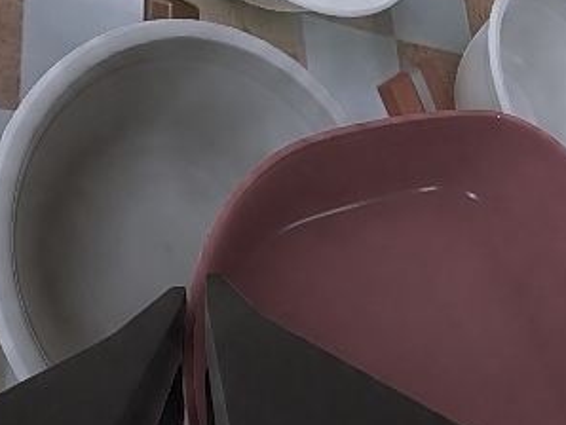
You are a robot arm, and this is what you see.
Input: Is the point at (466,251) more in the foreground than the point at (280,336)?
Output: no
Input: Depth-wise, the point at (217,46) or the point at (314,186): which comes first?
Output: the point at (314,186)
Input: Figure out whether the point at (498,340) or the point at (188,338) is nearer the camera.
Output: the point at (188,338)
